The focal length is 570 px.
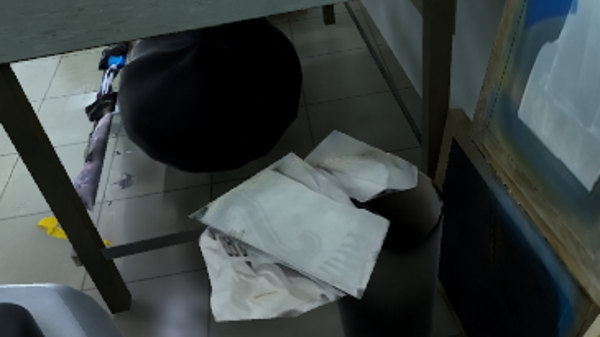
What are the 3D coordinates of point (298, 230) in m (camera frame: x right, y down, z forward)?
(-0.002, 0.091, 0.844)

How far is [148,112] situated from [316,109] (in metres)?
0.610

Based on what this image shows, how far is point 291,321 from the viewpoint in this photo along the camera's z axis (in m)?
1.248

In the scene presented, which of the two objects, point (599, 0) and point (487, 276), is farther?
point (487, 276)

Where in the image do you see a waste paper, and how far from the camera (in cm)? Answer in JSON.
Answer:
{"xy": [329, 240], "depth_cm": 82.3}

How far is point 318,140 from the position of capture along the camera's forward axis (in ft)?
5.608

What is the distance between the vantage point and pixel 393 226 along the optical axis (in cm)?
108.4

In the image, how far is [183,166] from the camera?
1399 mm

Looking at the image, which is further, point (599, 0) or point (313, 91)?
point (313, 91)

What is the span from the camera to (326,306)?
126.4cm

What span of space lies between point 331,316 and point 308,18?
141.6cm

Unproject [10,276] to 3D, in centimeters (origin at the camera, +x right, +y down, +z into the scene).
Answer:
(-70.8, 26.5, 146.2)

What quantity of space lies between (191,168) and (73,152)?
0.625m

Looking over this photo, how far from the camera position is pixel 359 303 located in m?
0.958

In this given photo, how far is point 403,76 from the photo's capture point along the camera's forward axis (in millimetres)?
1911

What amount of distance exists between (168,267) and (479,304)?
740mm

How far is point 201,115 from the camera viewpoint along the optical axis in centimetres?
133.9
